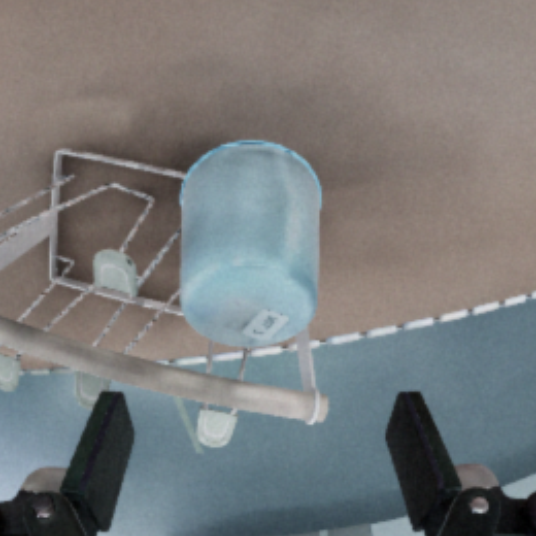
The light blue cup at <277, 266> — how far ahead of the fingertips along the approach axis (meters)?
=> about 0.06 meters
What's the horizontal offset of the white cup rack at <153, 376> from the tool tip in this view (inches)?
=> 2 inches to the left
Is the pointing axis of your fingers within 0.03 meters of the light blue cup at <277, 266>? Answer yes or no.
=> yes
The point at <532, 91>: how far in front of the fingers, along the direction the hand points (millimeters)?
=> about 223 millimeters
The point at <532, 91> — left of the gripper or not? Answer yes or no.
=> no
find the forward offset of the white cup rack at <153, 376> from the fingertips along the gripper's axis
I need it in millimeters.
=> about 49 millimeters
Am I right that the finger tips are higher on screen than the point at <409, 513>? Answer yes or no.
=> yes
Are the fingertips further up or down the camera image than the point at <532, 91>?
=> down
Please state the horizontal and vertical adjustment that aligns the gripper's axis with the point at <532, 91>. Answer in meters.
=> 0.26 meters to the right, 0.11 meters up
